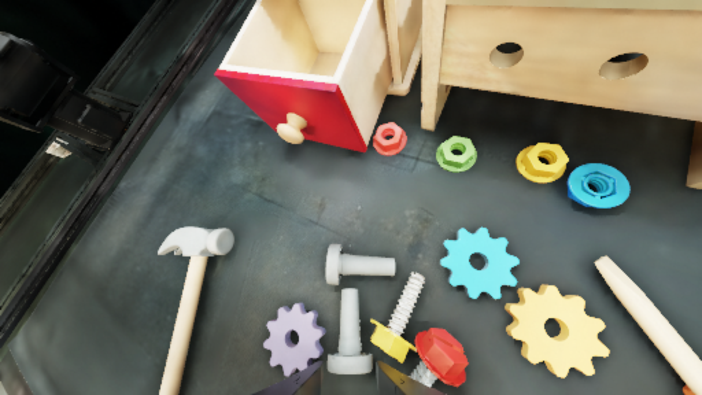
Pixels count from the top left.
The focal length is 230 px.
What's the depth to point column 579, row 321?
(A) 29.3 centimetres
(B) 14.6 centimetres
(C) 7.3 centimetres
B

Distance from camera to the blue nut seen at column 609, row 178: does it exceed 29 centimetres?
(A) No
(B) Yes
A

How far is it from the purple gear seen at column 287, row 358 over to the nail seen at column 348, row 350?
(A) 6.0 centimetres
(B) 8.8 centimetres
A

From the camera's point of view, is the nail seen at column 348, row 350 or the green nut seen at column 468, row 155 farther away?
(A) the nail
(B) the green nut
B

